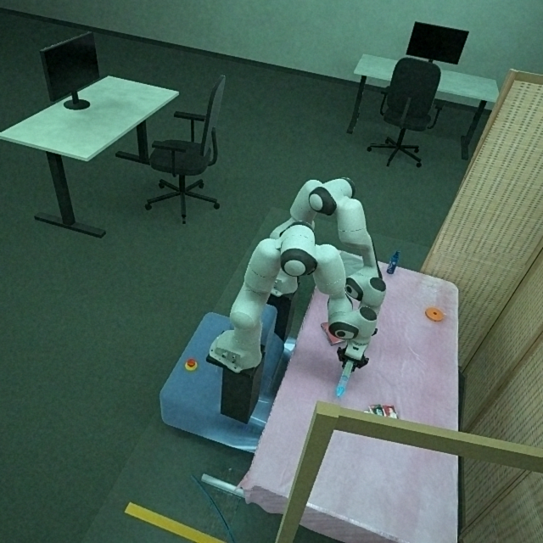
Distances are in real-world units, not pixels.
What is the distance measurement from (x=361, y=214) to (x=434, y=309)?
0.823m

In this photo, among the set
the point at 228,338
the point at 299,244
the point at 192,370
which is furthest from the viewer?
the point at 192,370

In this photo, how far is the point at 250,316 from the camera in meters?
1.611

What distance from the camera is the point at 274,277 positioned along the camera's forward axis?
1.569m

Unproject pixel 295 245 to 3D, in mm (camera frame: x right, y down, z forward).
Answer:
(77, -82, 1437)

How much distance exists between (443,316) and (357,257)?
560 millimetres

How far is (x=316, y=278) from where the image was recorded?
1.538 meters

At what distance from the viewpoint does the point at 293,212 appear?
194.0 centimetres

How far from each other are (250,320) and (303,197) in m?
0.582

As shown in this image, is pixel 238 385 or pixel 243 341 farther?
pixel 238 385

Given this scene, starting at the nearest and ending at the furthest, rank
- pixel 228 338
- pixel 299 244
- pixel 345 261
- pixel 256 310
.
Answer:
1. pixel 299 244
2. pixel 256 310
3. pixel 228 338
4. pixel 345 261

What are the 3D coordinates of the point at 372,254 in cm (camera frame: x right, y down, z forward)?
(41.8, -7.2, 188.0)

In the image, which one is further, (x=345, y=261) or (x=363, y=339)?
(x=345, y=261)

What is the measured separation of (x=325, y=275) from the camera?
1.501 m

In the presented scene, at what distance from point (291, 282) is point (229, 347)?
52.4 cm

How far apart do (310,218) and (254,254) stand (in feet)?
1.640

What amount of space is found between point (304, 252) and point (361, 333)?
46.1 cm

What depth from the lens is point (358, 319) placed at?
166.2cm

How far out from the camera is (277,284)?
2222 millimetres

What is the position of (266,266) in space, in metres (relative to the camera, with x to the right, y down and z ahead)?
(-0.016, -0.016, 1.515)

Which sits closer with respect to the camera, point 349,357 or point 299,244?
point 299,244

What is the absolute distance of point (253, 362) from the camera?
6.161 ft

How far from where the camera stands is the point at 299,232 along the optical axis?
4.872ft
